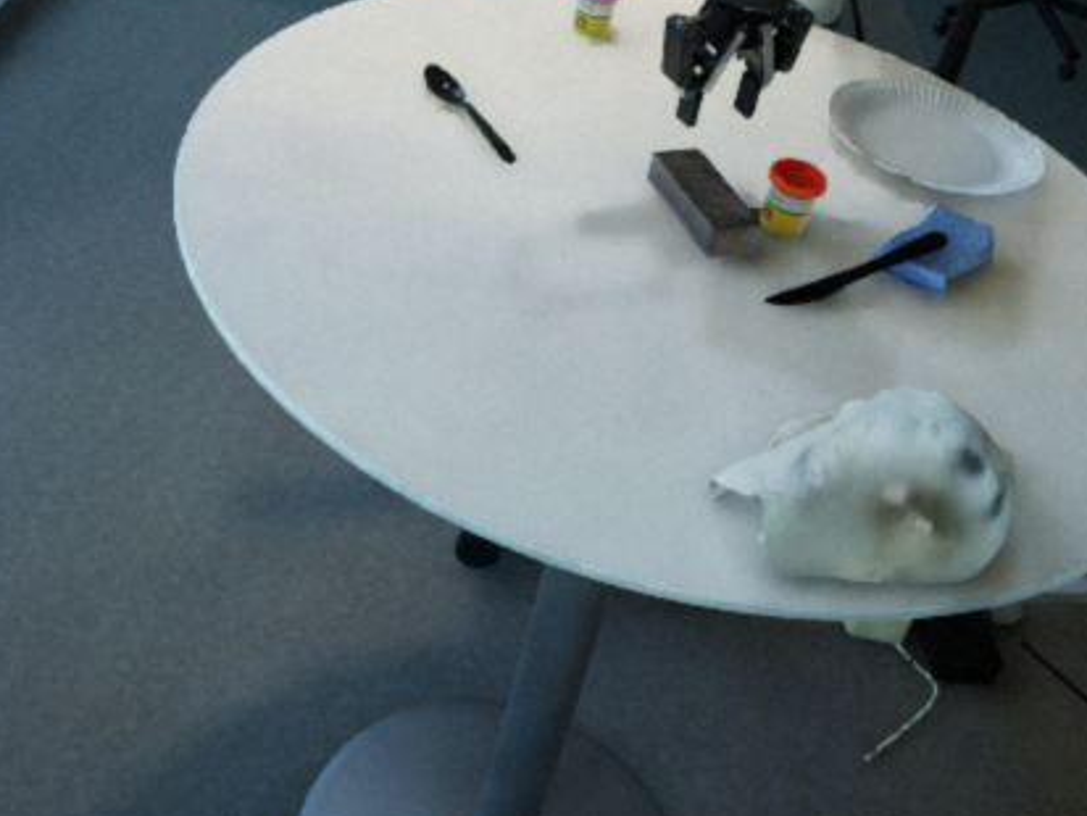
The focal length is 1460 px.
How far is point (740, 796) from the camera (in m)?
2.098
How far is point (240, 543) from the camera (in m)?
2.356
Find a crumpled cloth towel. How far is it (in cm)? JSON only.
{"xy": [943, 496], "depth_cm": 97.6}
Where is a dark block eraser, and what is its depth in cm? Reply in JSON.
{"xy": [706, 190], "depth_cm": 129.6}
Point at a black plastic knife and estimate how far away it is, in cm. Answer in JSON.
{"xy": [814, 288], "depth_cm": 123.3}
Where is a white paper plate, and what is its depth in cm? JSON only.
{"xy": [946, 153], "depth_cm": 146.2}
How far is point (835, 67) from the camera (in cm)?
159.3
